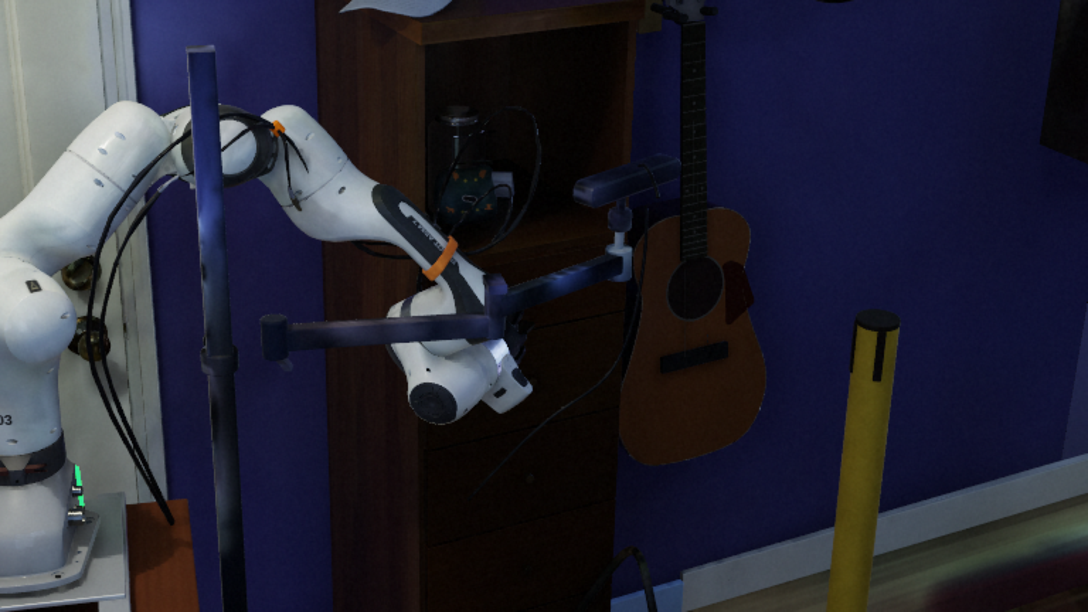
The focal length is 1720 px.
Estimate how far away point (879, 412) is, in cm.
275.0
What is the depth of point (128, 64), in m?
2.675
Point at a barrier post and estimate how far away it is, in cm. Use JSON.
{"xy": [860, 490], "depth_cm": 280.7}
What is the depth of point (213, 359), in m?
2.003
